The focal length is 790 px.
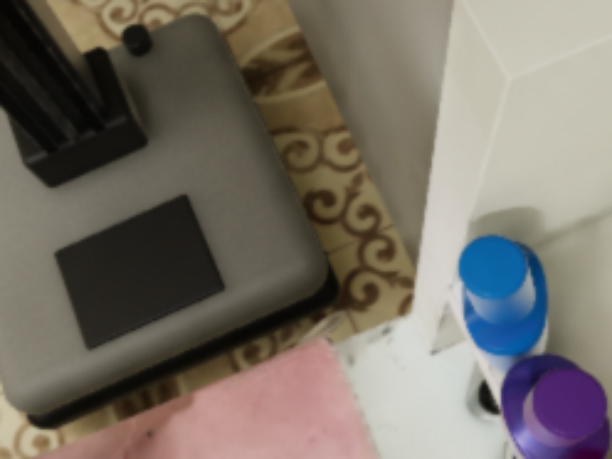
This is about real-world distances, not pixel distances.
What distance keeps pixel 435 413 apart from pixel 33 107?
74.7cm

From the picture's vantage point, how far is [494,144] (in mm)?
163

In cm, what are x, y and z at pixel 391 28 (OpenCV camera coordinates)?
(8.0, -18.9, 76.8)

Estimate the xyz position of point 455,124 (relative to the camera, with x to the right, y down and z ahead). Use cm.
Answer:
(3.3, -2.3, 18.0)

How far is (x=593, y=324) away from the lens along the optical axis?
251mm

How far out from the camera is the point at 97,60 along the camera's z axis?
1.07m

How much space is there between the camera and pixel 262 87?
1.36 meters

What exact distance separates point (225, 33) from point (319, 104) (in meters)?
0.22

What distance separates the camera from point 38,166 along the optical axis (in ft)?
3.43

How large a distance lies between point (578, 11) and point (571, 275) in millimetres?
132

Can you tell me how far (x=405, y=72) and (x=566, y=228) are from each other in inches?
21.65

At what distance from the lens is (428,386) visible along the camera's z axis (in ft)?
1.22

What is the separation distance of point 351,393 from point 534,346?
0.16 m

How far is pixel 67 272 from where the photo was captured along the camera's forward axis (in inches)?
41.69

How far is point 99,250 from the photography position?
3.494 ft

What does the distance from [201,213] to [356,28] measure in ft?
1.07

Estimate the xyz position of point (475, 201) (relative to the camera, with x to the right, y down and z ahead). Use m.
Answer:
(0.040, -0.007, 0.191)

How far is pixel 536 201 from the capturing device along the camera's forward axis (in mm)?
211
